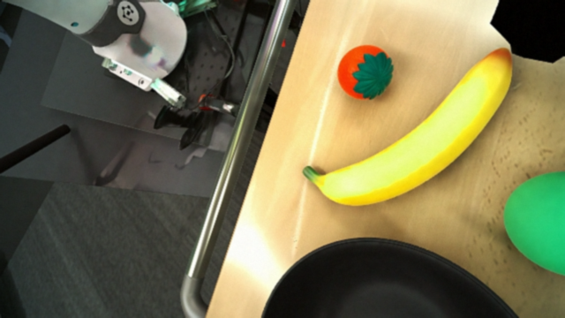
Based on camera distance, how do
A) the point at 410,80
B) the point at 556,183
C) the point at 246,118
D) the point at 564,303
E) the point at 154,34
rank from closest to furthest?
the point at 556,183
the point at 564,303
the point at 410,80
the point at 246,118
the point at 154,34

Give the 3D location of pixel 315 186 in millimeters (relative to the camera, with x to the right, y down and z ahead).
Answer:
(32, 27, 271)

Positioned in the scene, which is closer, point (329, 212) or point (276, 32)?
point (329, 212)

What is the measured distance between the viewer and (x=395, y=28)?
26.5 cm

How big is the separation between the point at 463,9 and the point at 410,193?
164 millimetres

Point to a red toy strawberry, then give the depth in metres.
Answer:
(370, 77), 0.227 metres

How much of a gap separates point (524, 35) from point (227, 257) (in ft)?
1.028

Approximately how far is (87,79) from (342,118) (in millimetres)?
721

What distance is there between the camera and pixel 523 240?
0.165m

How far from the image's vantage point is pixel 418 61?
0.251 meters

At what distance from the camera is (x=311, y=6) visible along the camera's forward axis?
1.021 feet

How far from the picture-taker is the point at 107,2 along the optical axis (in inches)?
16.76

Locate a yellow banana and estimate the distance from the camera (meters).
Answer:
(458, 124), 0.197 meters

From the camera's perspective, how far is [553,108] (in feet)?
0.668

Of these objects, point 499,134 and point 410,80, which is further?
point 410,80

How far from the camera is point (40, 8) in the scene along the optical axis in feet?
1.272

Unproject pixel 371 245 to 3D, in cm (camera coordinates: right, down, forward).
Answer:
(6.1, 5.9, 19.5)

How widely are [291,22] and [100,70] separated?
0.487 m

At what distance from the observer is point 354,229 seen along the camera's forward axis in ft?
0.815
